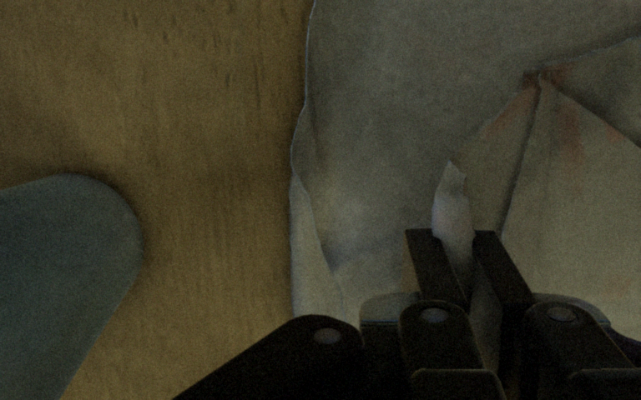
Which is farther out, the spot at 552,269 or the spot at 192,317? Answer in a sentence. Between the spot at 552,269 and the spot at 192,317, the more distant from the lens is the spot at 192,317.
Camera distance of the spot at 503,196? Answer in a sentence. Relative to the camera, the spot at 503,196 sits at a depth of 202 mm.
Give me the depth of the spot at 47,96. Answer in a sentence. The spot at 47,96 lies at roughly 295 mm from the camera.
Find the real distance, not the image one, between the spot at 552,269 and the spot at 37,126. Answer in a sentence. A straight line from the spot at 552,269 to the spot at 37,126 would be 200 mm long.
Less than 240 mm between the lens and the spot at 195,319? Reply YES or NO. NO
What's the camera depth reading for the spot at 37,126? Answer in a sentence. Along the camera's viewing axis, the spot at 37,126 is 300 mm out.
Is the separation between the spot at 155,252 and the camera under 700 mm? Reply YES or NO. YES
